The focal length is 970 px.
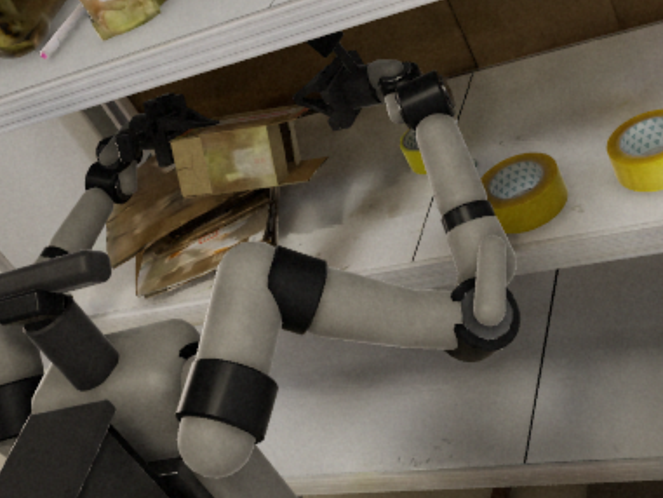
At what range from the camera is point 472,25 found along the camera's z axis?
1.653 meters

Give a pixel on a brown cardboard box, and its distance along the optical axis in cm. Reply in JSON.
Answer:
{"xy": [214, 157], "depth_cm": 138.4}

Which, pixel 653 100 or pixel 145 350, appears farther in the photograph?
pixel 653 100

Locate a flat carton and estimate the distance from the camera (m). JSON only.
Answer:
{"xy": [211, 255], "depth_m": 1.574}

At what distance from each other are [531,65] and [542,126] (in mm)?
196

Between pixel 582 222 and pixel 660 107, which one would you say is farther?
pixel 660 107

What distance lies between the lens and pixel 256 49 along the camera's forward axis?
46.22 inches

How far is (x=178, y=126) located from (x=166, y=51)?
0.777 feet

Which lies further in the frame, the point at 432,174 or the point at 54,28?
the point at 54,28

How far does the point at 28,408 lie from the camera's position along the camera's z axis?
3.685ft

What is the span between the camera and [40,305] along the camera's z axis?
97.8cm

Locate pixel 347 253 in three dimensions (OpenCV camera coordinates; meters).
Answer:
(0.024, 0.007, 1.458)

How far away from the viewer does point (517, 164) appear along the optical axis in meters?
1.344

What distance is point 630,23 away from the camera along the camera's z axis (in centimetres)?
158.8

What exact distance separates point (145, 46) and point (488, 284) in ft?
1.761

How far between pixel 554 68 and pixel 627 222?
44.7cm

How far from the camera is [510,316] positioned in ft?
3.598

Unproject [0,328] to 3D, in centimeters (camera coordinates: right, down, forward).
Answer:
(-38.0, 9.1, 112.4)

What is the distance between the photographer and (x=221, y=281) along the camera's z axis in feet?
3.430
